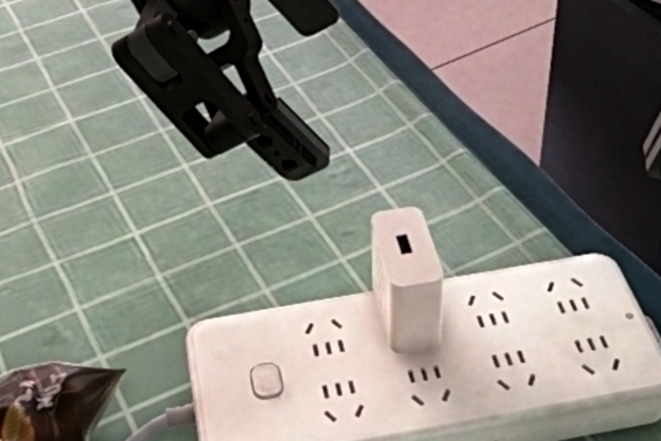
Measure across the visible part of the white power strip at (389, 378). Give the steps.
Real size: about 24.3 cm
Endpoints: (167, 420), (655, 328)
Apparent size = sqrt((655 - 167)^2 + (420 - 328)^2) = 497 px
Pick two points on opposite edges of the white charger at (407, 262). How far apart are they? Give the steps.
Real size: about 7.0 cm
Endpoints: (406, 207), (409, 351)
Apparent size = sqrt((409 - 406)^2 + (351 - 207)^2) = 144 px
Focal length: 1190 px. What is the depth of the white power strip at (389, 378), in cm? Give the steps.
Depth = focal length * real size / apparent size = 1190 * 24.3 / 497 = 58.2 cm
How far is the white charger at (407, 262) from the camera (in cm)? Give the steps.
Depth = focal length * real size / apparent size = 1190 * 7.0 / 144 = 57.8 cm
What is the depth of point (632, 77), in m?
0.87
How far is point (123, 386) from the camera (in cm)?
61.1
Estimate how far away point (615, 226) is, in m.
0.96
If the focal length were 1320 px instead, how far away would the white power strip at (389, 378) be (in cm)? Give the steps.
Depth = focal length * real size / apparent size = 1320 * 24.3 / 497 = 64.5 cm
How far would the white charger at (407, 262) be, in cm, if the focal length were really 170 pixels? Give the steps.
Depth = focal length * real size / apparent size = 170 * 7.0 / 144 = 8.3 cm
